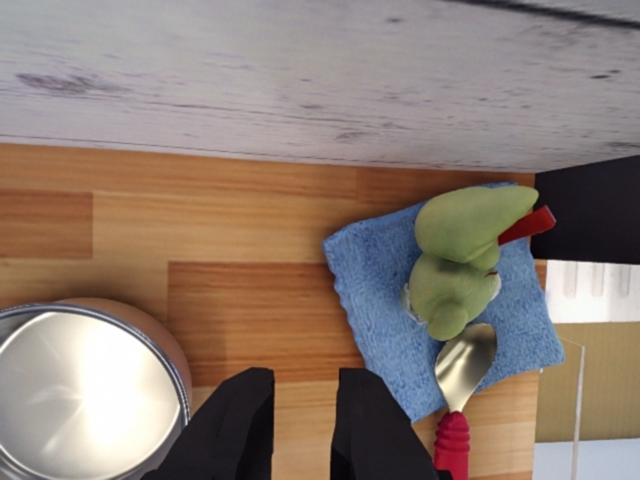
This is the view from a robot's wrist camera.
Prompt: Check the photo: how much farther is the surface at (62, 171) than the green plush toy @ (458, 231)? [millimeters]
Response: The range offset of the surface at (62, 171) beyond the green plush toy @ (458, 231) is 22 millimeters.

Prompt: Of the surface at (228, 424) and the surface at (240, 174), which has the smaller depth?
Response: Comparing the surface at (228, 424) and the surface at (240, 174), the smaller distance from the camera belongs to the surface at (228, 424).

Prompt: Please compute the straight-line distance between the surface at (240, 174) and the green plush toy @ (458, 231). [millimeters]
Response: The direct distance between the surface at (240, 174) and the green plush toy @ (458, 231) works out to 97 millimeters.

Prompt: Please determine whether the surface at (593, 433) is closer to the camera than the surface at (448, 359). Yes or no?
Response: No.

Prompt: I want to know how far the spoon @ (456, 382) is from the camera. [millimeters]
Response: The distance from the camera to the spoon @ (456, 382) comes out to 170 millimeters.

